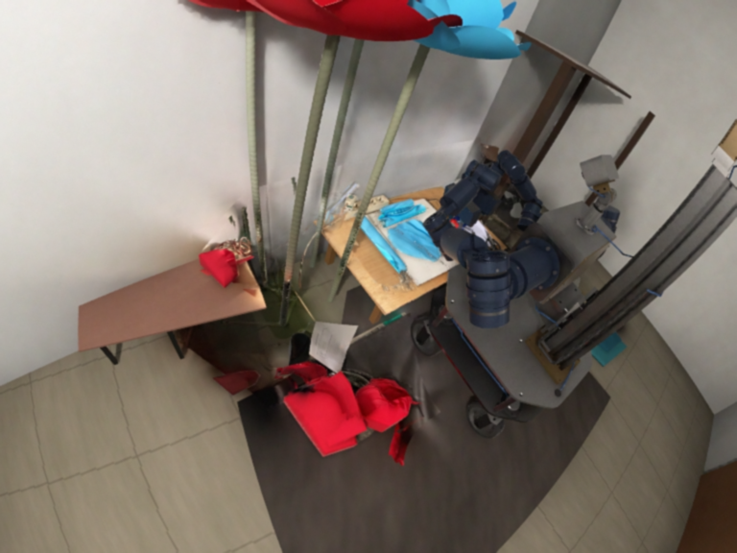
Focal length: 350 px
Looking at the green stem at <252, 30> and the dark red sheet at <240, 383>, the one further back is the dark red sheet.
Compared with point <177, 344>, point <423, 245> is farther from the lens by 38.6 cm.
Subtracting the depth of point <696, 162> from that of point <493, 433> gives -29.3 cm.
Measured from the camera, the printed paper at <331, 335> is 133.0 cm away.
